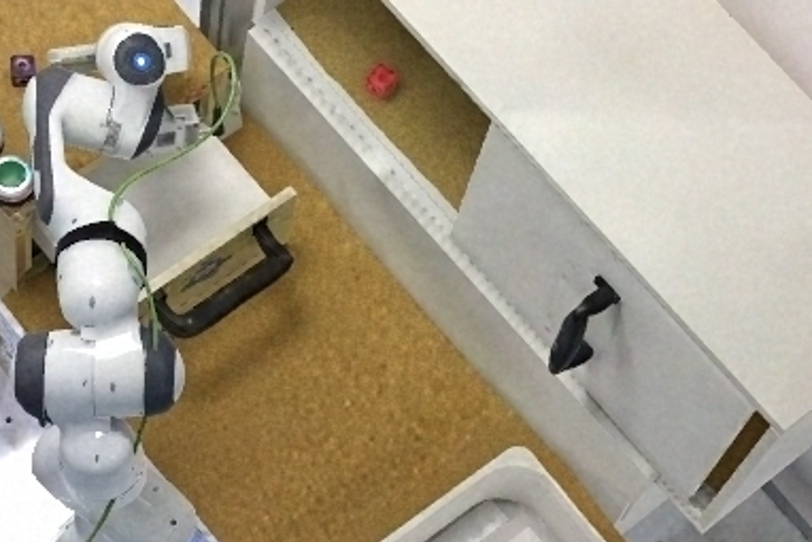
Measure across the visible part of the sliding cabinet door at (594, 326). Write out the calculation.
Physical size ≈ 50.2 cm
Endpoints: (467, 188), (718, 461)
Apparent size = √((718 − 467)² + (461 − 188)²) = 371 px
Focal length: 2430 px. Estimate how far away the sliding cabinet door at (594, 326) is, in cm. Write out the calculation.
Distance = focal length × physical size / apparent size = 2430 × 50.2 / 371 = 328.8 cm
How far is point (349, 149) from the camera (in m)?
3.530
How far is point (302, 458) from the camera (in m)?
3.580
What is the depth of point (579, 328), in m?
3.161
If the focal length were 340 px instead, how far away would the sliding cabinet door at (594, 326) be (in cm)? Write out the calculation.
Distance = focal length × physical size / apparent size = 340 × 50.2 / 371 = 46.0 cm
